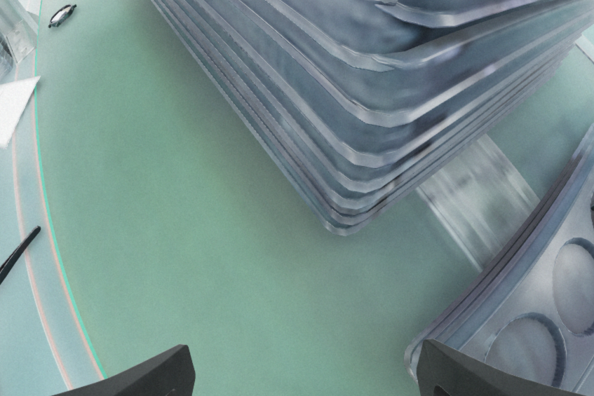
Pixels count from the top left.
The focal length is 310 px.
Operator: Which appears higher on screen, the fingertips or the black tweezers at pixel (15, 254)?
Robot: The black tweezers at pixel (15, 254)
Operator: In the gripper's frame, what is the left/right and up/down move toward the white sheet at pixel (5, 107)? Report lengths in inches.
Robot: Left by 14.6 in, then up by 4.9 in
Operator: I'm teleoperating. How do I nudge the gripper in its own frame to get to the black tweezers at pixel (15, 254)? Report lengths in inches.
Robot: Left by 9.6 in, then down by 0.6 in, then forward by 3.6 in
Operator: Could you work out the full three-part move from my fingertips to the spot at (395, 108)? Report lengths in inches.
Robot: Right by 0.9 in, then up by 2.8 in, then forward by 0.3 in
